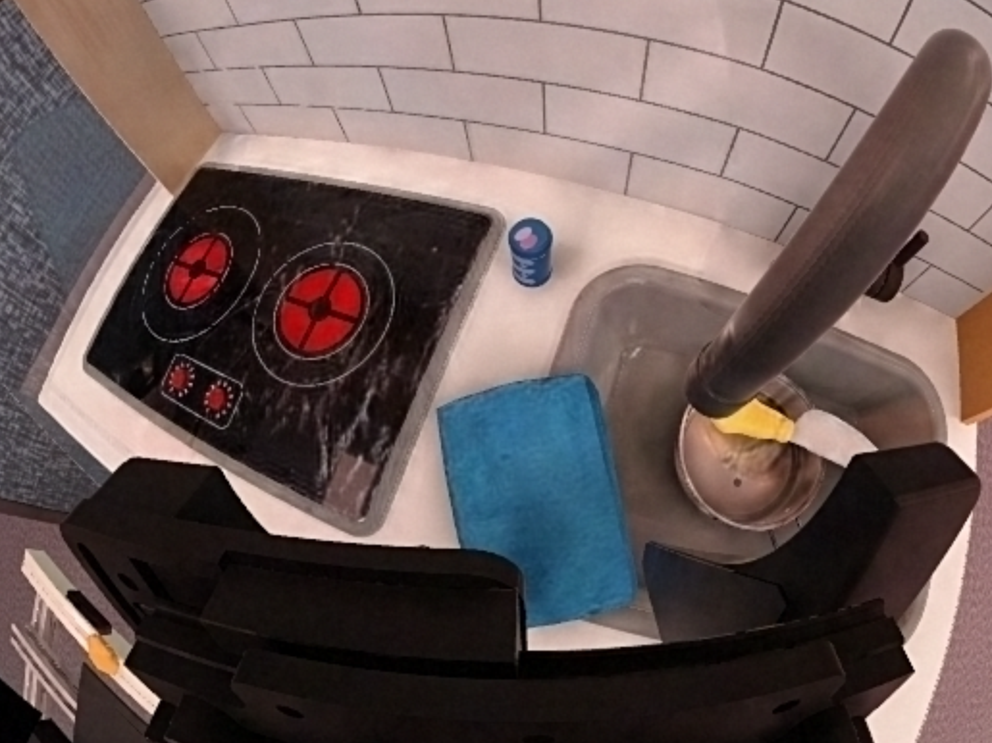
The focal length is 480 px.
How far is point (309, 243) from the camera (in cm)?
27.4
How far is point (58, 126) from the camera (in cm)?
25.3
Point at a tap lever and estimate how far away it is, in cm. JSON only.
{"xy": [915, 243], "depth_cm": 17.1}
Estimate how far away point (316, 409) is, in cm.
23.3
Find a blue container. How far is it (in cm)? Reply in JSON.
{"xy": [526, 270], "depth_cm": 23.8}
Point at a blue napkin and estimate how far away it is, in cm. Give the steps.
Location: (528, 514)
Edge pixels: (452, 519), (618, 486)
Apparent size = √((618 - 452)² + (519 - 486)²) = 169 px
Real size ≈ 7.6 cm
Depth = focal length × real size / apparent size = 480 × 7.6 / 169 = 21.6 cm
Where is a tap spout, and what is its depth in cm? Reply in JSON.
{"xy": [881, 181], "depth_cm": 6.8}
